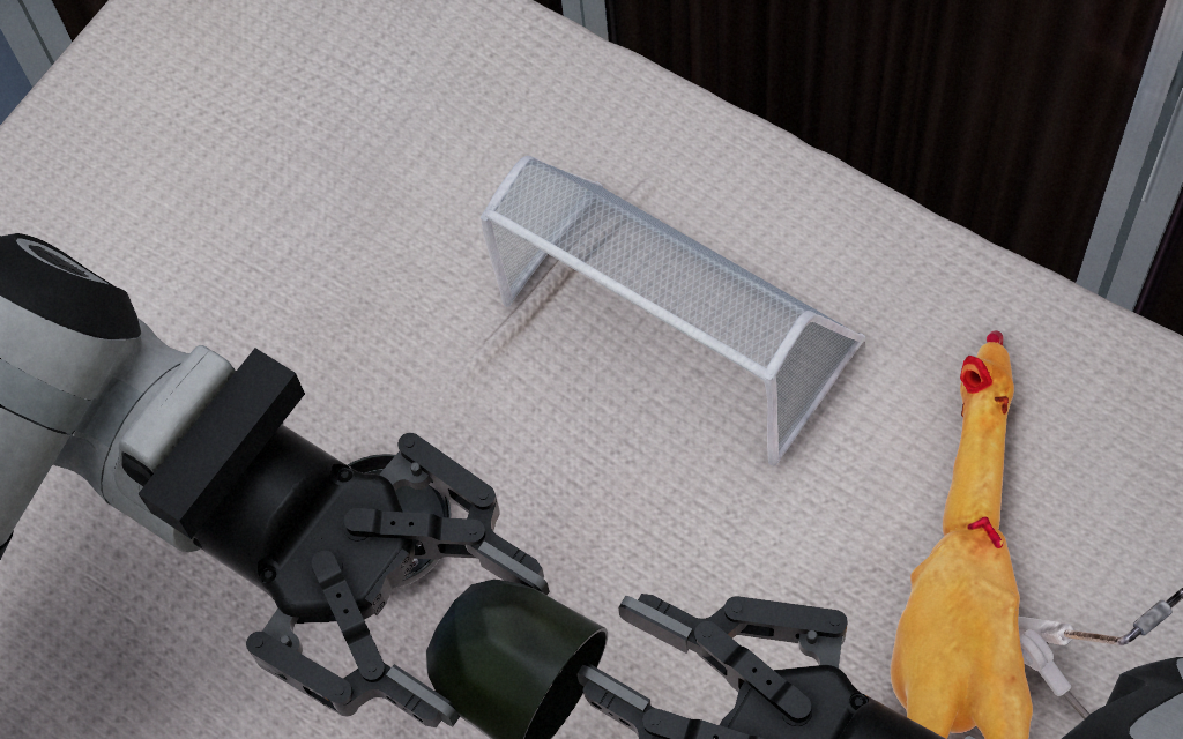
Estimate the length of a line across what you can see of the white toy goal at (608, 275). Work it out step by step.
Real span ≈ 23.3 cm
Endpoints: (488, 203), (820, 401)
Apparent span = √((820 - 488)² + (401 - 203)²) = 387 px
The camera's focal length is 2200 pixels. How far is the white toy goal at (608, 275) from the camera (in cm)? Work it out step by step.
Distance from the camera = focal length · real span / apparent span = 2200 · 23.3 / 387 = 132.5 cm
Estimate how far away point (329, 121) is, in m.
1.44
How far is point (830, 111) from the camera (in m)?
1.89
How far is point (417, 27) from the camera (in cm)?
146.7
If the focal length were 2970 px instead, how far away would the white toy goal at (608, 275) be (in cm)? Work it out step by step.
Distance from the camera = focal length · real span / apparent span = 2970 · 23.3 / 387 = 178.8 cm
